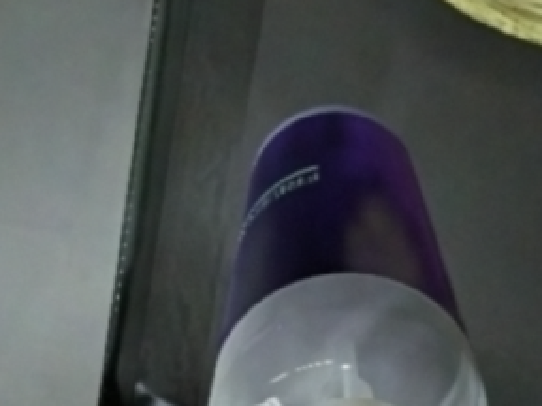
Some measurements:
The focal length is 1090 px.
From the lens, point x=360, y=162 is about 24.8 cm away.
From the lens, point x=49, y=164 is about 123.9 cm away.
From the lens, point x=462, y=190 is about 38.5 cm away.
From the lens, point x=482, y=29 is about 36.9 cm away.
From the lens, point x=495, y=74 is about 37.3 cm away.
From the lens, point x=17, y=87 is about 121.6 cm away.
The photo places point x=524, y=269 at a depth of 39.2 cm.
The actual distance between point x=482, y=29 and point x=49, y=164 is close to 92.7 cm.
